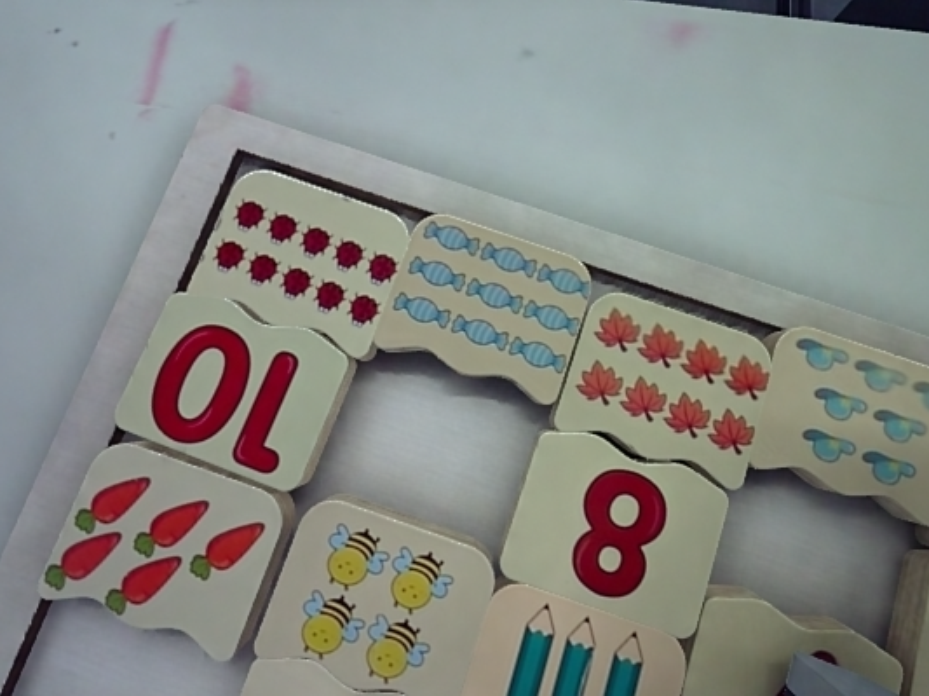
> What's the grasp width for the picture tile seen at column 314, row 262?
3.5 centimeters.
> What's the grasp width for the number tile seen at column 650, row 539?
3.6 centimeters.
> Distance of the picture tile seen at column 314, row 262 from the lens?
8.3 centimeters.
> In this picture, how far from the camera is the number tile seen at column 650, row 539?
7.8 centimeters.
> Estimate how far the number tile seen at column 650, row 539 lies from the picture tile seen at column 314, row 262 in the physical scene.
7.8 centimeters.
